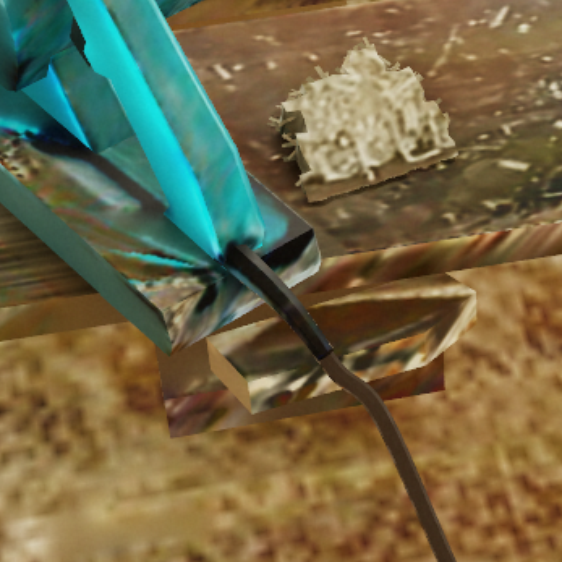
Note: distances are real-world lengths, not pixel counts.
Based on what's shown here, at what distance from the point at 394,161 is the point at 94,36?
0.167 m

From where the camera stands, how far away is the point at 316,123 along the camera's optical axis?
118.4 centimetres

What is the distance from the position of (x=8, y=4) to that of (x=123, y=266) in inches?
5.10

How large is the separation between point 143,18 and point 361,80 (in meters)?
0.152

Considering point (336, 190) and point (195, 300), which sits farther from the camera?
point (336, 190)

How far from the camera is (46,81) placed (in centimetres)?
116.6

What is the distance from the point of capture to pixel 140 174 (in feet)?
3.778

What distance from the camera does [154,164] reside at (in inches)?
43.93

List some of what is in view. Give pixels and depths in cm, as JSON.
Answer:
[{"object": "teal electric planer", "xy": [122, 154], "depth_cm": 116.0}]

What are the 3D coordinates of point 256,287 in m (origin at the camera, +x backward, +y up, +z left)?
(-1.093, -0.003, 0.011)

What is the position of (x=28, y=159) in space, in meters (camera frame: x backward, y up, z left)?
(-1.157, 0.057, 0.118)

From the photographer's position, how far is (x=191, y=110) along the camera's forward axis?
42.86 inches

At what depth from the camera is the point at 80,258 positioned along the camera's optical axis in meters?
1.137

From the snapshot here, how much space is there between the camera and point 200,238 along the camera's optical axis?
1.115 meters

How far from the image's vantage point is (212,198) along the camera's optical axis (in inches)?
43.08

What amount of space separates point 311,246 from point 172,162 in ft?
0.263
